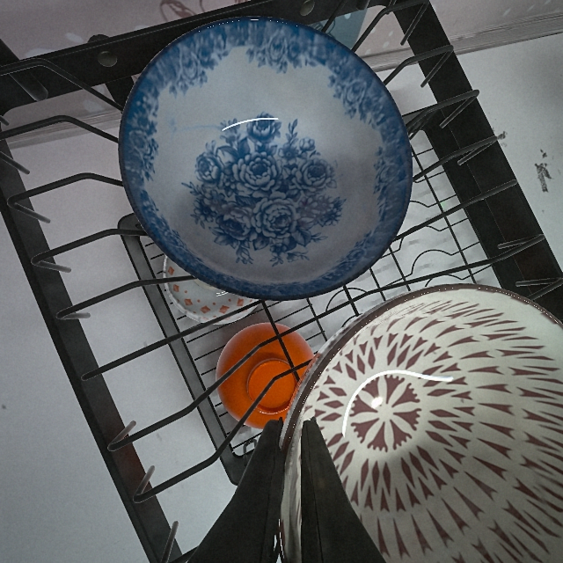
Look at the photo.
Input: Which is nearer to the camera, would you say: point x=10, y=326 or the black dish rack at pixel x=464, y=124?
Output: The black dish rack at pixel x=464, y=124.
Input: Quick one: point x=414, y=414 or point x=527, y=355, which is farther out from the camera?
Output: Point x=414, y=414.
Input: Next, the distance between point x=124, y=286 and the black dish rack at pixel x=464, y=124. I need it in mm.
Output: 173 mm.
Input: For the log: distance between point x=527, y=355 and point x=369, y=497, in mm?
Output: 83 mm.
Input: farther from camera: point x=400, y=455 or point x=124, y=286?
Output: Point x=400, y=455.
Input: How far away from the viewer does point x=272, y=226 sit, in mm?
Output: 161 mm.
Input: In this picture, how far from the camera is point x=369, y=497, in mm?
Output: 120 mm.
